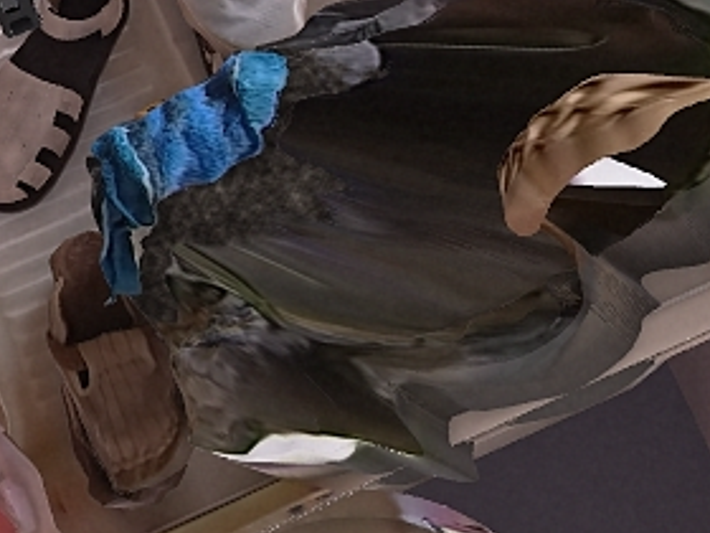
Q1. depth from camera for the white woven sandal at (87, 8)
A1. about 147cm

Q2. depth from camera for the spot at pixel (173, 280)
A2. about 122cm

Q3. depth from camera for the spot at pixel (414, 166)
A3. about 123cm

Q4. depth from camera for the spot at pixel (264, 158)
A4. about 119cm

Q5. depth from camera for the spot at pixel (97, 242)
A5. about 139cm

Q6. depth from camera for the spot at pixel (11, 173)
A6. about 141cm

